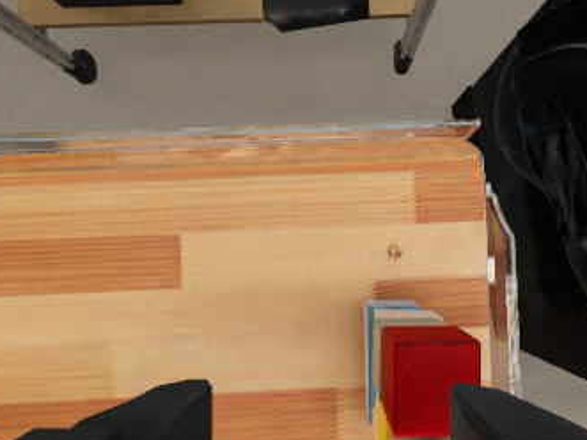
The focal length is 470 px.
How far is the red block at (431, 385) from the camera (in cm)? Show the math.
Real size ≈ 3.7 cm
Edges: (431, 326), (431, 436)
Apparent size = 436 − 326 = 110 px
Depth = focal length × real size ÷ apparent size = 470 × 3.7 ÷ 110 = 15.8 cm
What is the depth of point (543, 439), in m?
0.071
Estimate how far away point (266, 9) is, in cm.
29.2
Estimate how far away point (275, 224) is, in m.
0.265
